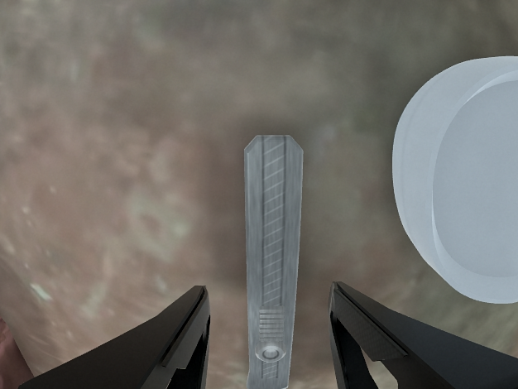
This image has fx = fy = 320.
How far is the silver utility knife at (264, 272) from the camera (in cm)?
13.2
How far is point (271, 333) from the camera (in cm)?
13.2
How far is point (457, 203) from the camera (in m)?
0.095
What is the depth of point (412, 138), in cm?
9.3
